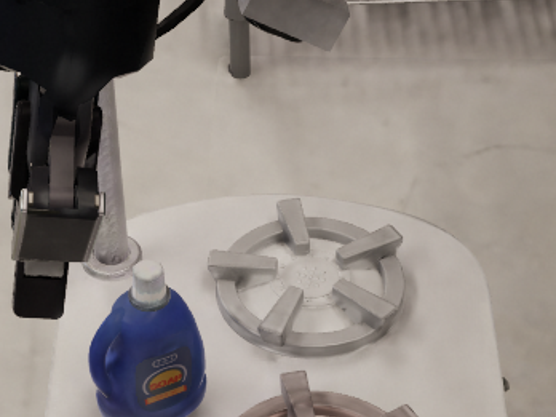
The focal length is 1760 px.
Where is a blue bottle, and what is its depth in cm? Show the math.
Position in the image: (130, 342)
Endpoints: (89, 372), (204, 345)
Apparent size = sqrt((204 - 89)^2 + (372 - 345)^2) = 118 px
Actual size: about 7.5 cm
Depth = focal length * actual size / apparent size = 1760 * 7.5 / 118 = 111.9 cm
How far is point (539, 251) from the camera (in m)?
1.876
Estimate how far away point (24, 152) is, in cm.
70.9
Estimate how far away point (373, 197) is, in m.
1.959
